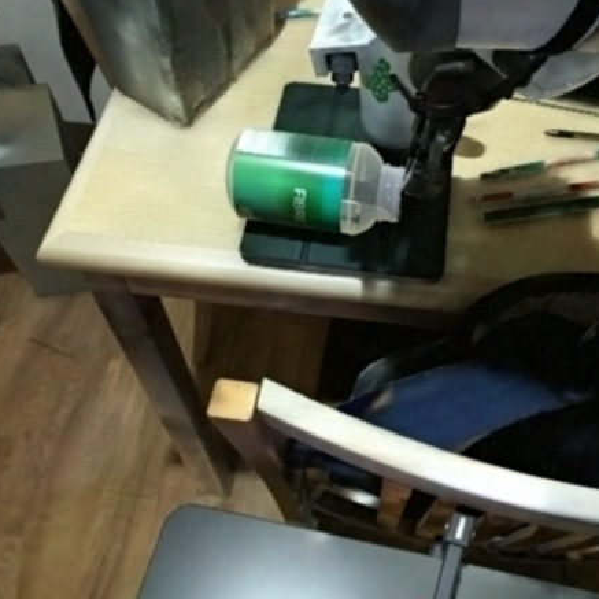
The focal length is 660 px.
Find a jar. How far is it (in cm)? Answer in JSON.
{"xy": [259, 192], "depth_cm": 57.7}
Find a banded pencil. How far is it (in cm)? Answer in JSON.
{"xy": [496, 173], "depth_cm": 67.7}
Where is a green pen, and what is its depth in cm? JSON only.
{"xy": [580, 206], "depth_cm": 65.3}
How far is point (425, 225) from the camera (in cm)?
63.4
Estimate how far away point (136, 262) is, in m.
0.634
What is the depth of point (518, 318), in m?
0.517
